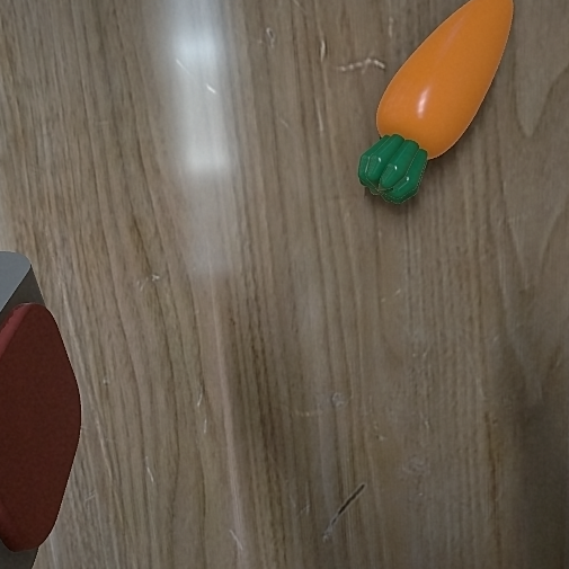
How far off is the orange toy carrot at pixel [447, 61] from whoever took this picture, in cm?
It's roughly 16.5 centimetres from the lens.
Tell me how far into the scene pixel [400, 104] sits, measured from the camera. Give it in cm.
The camera is 16.9 centimetres from pixel [400, 104].
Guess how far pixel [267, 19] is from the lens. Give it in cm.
It's roughly 19.6 centimetres from the lens.
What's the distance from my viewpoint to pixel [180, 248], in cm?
Its depth is about 21.3 centimetres.
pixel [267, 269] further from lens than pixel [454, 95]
Yes.
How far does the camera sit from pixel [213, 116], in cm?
Looks like 20.3 centimetres.
